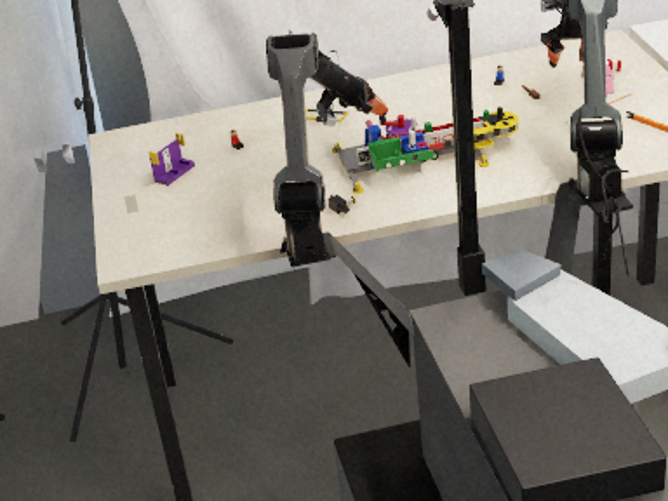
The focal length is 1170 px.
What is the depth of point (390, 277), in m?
3.416
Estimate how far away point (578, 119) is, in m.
2.278
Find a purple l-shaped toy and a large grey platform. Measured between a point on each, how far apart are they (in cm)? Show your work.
Purple l-shaped toy: pixel (174, 150), depth ≈ 274.6 cm
Large grey platform: pixel (350, 162), depth ≈ 262.4 cm
Difference in the image plane ≈ 39.9 cm
Depth difference = 274.6 − 262.4 = 12.2 cm
Distance = √(difference in the image plane² + depth difference²) = √(39.9² + 12.2²) = 41.7 cm
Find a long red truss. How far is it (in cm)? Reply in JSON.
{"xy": [434, 134], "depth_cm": 257.3}
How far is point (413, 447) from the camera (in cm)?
255.1
